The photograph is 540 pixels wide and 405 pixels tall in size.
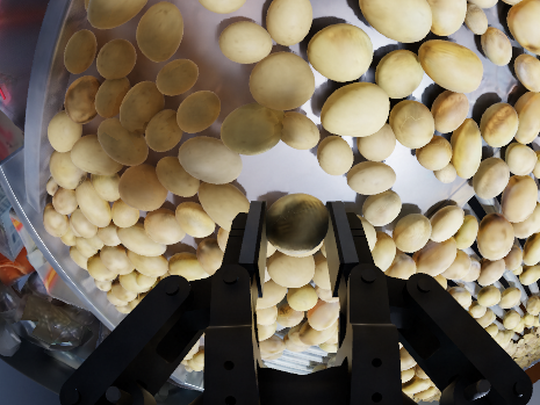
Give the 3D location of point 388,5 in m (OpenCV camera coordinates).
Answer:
(0.064, -0.107, 0.105)

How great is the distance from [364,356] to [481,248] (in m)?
0.27

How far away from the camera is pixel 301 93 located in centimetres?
14.4

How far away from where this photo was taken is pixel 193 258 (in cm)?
26.0

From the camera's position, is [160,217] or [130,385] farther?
[160,217]

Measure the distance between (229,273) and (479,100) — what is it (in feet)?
0.73

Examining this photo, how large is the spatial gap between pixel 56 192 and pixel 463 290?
51.1 cm

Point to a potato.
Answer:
(294, 234)

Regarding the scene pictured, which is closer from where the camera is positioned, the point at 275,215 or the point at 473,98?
the point at 275,215

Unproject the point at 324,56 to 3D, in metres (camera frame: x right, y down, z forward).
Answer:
(0.031, -0.085, 0.134)

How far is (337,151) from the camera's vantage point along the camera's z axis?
0.548 feet

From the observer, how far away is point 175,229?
224 mm

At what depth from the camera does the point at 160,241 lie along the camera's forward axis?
22.8 cm

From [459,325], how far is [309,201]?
0.235 ft

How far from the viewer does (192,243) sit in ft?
0.89

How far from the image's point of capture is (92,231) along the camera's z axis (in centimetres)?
24.7

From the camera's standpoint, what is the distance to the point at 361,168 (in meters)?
0.18

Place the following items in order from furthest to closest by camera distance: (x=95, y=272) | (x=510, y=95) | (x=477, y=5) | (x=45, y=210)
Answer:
(x=95, y=272) > (x=45, y=210) > (x=510, y=95) > (x=477, y=5)
